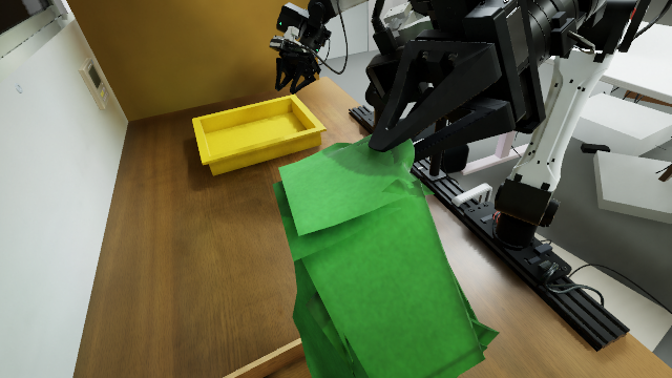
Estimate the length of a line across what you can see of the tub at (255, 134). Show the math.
Physical size ≈ 35.3 cm
Edges: (198, 148), (318, 119)
Apparent size = sqrt((318 - 198)^2 + (148 - 119)^2) = 123 px
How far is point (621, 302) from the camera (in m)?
1.32
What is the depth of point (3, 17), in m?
0.74
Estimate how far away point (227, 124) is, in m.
1.13
